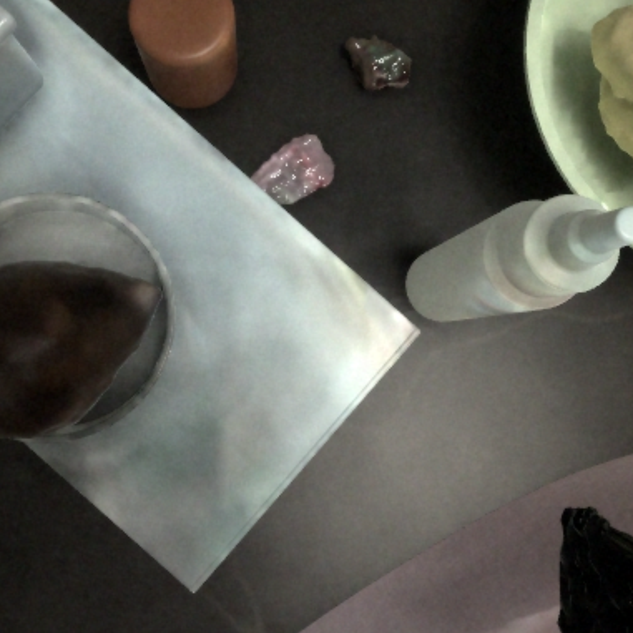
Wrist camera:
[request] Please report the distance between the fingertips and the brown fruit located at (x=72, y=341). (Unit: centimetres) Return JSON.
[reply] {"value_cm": 6.7}
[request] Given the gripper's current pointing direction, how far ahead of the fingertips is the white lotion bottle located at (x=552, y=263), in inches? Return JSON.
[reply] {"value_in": 3.6}
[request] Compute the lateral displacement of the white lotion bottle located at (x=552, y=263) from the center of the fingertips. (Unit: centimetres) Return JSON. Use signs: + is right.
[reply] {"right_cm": 8.5}
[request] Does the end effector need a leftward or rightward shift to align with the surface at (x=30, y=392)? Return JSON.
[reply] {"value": "left"}
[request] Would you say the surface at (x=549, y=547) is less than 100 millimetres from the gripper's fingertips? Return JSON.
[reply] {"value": false}
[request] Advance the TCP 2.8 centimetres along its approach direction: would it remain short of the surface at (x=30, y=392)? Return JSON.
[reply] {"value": true}
